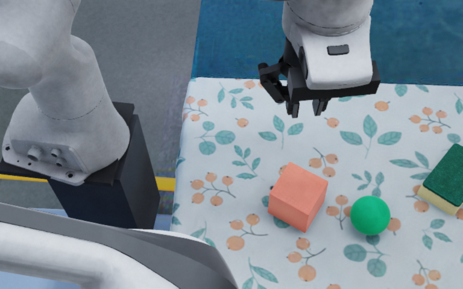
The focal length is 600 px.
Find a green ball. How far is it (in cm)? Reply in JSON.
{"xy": [371, 220], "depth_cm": 92.5}
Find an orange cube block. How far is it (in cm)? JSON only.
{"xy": [299, 192], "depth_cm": 94.0}
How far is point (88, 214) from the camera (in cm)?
118.1
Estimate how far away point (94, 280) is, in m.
0.369
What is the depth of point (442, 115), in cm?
109.2
